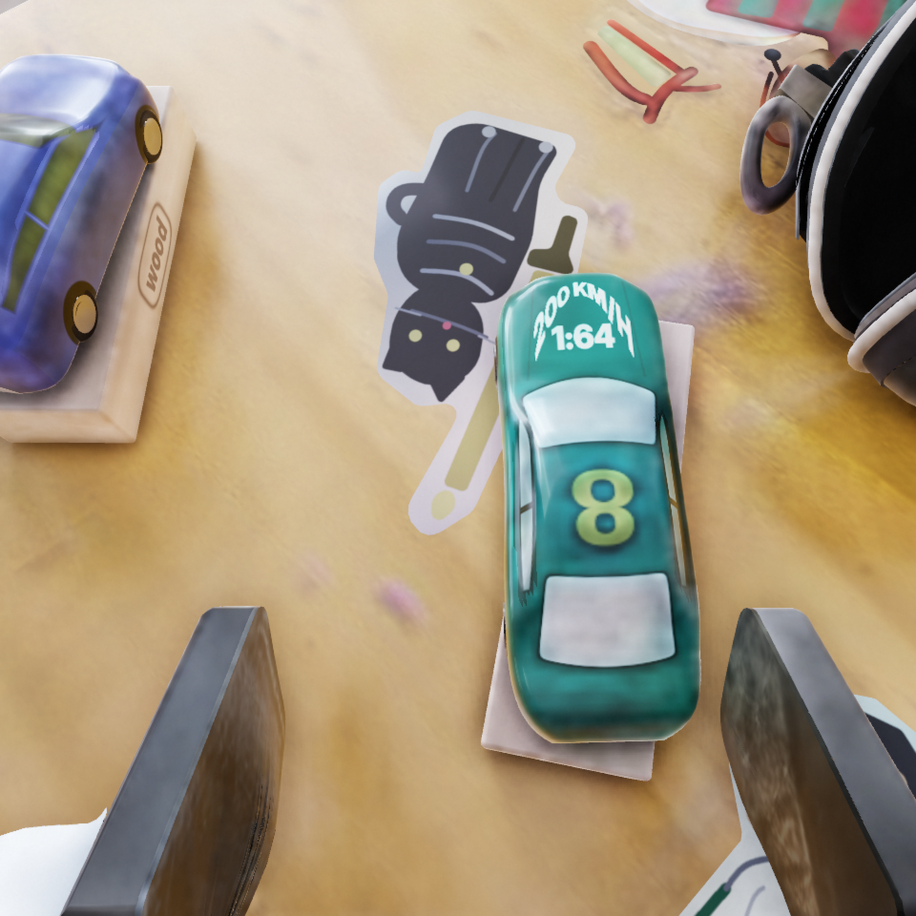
the green toy car at (640, 671) width across (millimeters): 25
the green toy car at (640, 671) actual length (millimeters): 70
